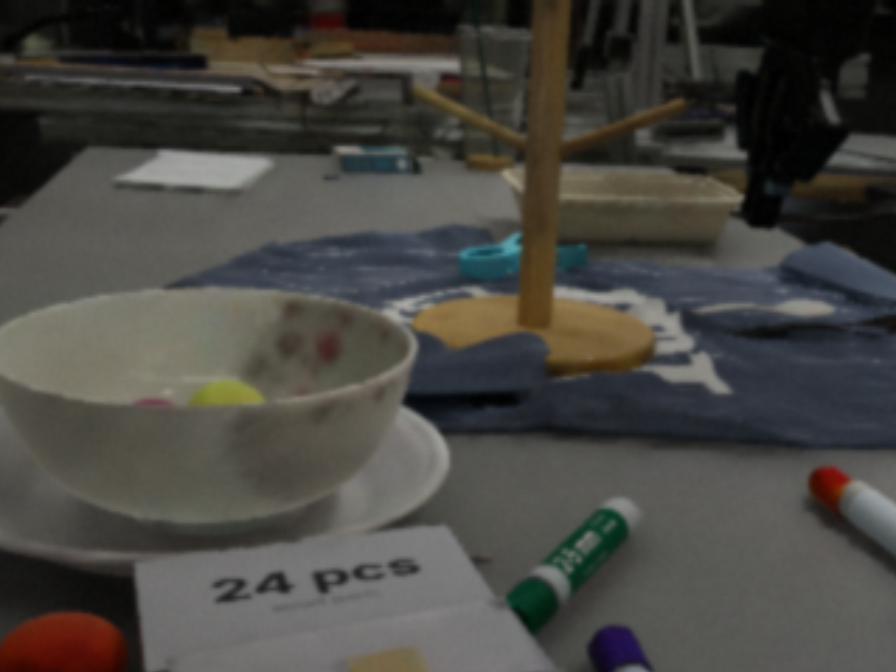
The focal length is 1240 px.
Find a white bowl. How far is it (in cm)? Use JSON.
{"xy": [77, 350], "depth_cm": 57.3}
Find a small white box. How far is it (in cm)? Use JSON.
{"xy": [203, 659], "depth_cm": 37.1}
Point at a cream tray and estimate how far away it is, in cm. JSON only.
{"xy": [582, 212], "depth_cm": 114.2}
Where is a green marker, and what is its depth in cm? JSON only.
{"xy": [574, 566], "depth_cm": 48.9}
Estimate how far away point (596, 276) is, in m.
1.03
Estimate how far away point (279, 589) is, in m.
0.42
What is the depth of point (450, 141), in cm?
180.5
